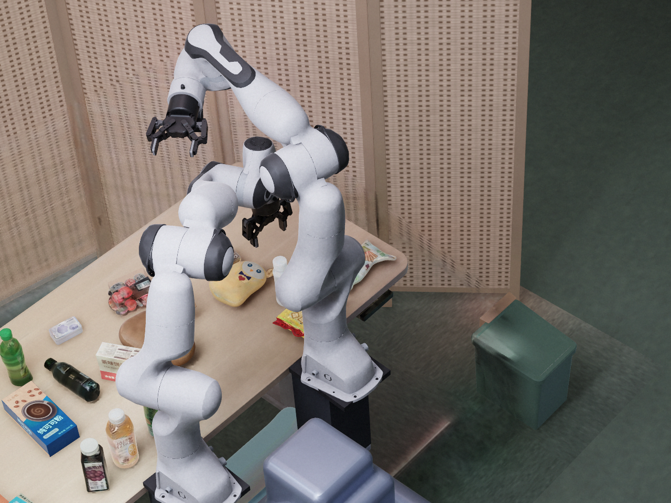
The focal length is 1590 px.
Input: Find the depth of the dark grape juice bottle located at (x=92, y=475). Answer in a sentence.
Output: The dark grape juice bottle located at (x=92, y=475) sits about 3.85 metres away.
Input: Find the distance between the surface at (x=88, y=350) and the camera. Answer in a sentence.
Output: I'd estimate 4.23 metres.
Input: For this image, determine the depth of the small box located at (x=61, y=331). Tell me briefly.
Output: Maybe 4.26 metres.
Input: Less than 3 metres between the lens and the surface at (x=129, y=55)? Yes or no?
Output: No
Input: Are the camera and the amber drink bottle located at (x=124, y=433) more than 3 metres apart? Yes or no?
Output: Yes
Input: i need the depth for the yellow plush toy located at (x=227, y=289)
Answer in a sentence.
Output: Its depth is about 4.29 metres.
